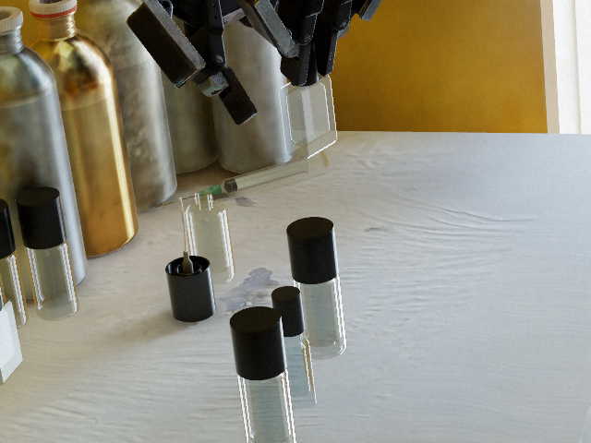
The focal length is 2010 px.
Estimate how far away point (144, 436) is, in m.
1.299
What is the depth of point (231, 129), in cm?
162.5
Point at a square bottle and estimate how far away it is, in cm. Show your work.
Pixel: (303, 107)
Endpoints: (281, 119), (334, 113)
Size in the image = √((334 - 281)² + (119 - 113)²) = 53 px
Actual size ≈ 3.8 cm
Depth = focal length · actual size / size in the image = 2010 · 3.8 / 53 = 144.1 cm
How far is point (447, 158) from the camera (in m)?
1.631
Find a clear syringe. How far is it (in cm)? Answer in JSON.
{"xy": [237, 182], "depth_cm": 160.8}
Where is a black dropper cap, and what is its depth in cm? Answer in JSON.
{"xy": [183, 285], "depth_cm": 141.5}
